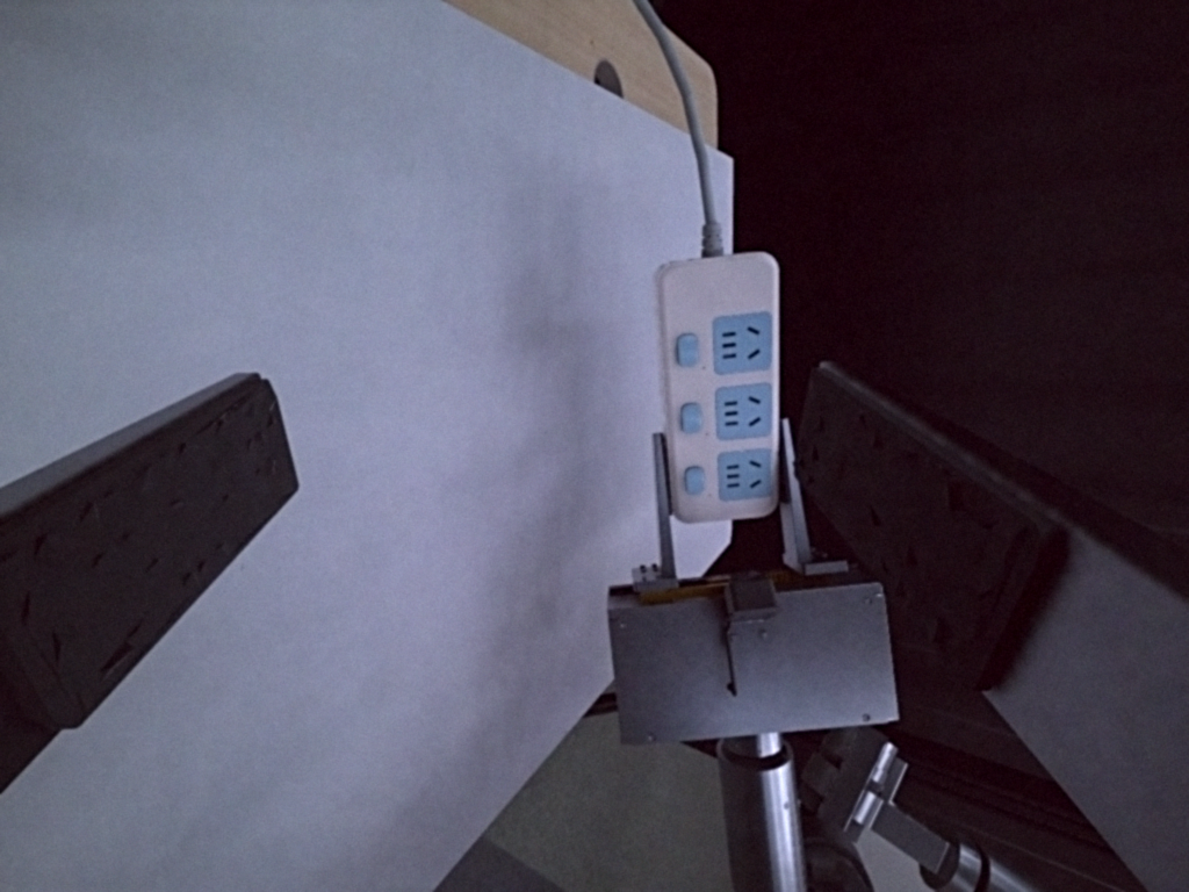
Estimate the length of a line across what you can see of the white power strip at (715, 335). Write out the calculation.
Actual size ≈ 18.1 cm
Endpoints: (715, 220), (715, 521)
Size in pixels = 521 − 220 = 301 px
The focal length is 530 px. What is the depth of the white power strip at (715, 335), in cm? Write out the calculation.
Depth = focal length × actual size / size in pixels = 530 × 18.1 / 301 = 31.9 cm
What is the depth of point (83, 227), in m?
0.17
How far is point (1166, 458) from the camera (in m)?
1.21
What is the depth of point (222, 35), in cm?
19.1
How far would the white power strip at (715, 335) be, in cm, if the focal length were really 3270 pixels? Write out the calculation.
Depth = focal length × actual size / size in pixels = 3270 × 18.1 / 301 = 196.6 cm
